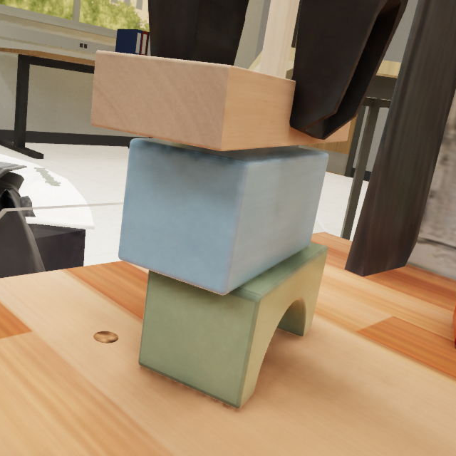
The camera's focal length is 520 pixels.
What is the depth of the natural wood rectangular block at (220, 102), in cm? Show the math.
Real span ≈ 1.4 cm
Edges: (216, 150), (225, 64)
Span in the image = √((225 − 216)² + (150 − 64)²) = 86 px
Depth = focal length × real span ÷ span in the image = 520 × 1.4 ÷ 86 = 8.5 cm
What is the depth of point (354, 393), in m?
0.136
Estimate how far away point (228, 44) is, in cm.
13.9
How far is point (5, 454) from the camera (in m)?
0.097
